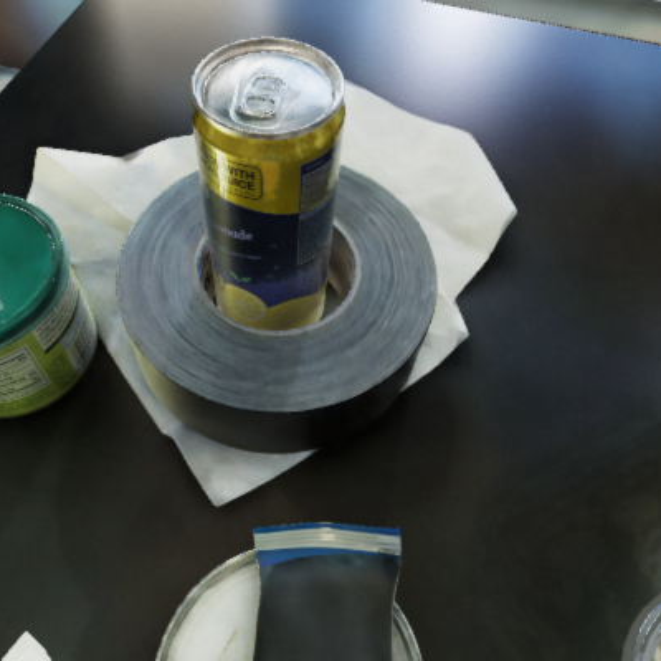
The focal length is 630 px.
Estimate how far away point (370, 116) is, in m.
0.428
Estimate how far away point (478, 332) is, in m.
0.342
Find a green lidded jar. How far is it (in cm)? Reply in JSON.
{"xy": [68, 337], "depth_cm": 29.8}
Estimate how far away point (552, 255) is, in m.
0.373
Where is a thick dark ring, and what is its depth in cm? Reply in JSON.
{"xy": [172, 311], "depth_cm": 29.0}
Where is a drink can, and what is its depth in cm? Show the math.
Pixel: (260, 195)
Edges: (201, 184), (336, 184)
Apparent size = 336 - 201 = 135 px
True size ≈ 5.3 cm
Distance from the camera = focal length * true size / apparent size = 630 * 5.3 / 135 = 24.7 cm
